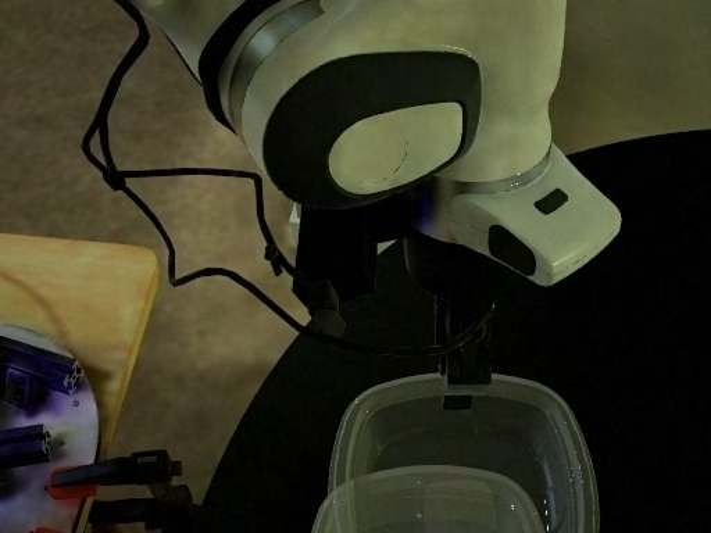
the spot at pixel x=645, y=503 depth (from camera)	80.8 cm
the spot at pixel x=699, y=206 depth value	96.8 cm
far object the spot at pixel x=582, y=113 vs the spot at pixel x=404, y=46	The spot at pixel x=582, y=113
